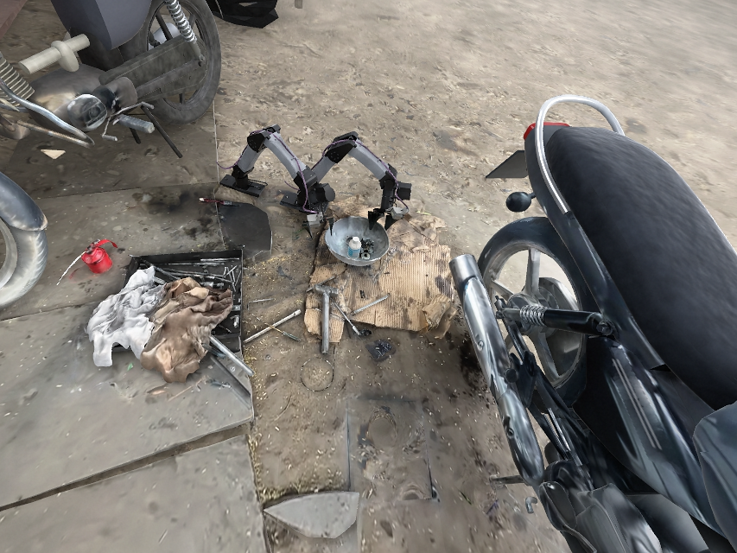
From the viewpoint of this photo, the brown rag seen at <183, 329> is 3.5 ft away.
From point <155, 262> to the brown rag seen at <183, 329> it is 1.3 ft.
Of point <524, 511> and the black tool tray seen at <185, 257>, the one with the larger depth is the black tool tray seen at <185, 257>.
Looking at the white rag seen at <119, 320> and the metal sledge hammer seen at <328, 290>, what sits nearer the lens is the white rag.
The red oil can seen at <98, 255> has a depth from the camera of 3.9 ft.
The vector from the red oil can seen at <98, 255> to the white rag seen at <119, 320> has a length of 1.1 ft.
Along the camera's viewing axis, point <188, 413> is 3.3 ft out.
